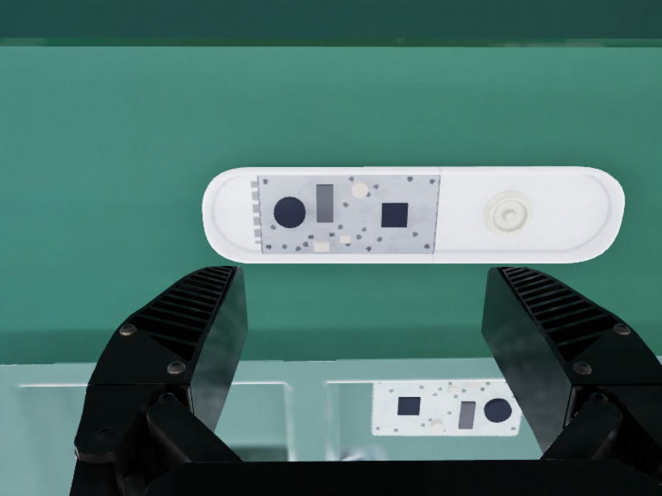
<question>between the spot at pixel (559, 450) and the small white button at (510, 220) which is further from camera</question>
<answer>small white button at (510, 220)</answer>
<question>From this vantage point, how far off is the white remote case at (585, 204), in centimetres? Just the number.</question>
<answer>21.9</answer>
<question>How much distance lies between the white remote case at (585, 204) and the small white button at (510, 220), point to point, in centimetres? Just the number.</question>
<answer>2.9</answer>
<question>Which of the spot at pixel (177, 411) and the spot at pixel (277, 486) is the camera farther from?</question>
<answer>spot at pixel (177, 411)</answer>
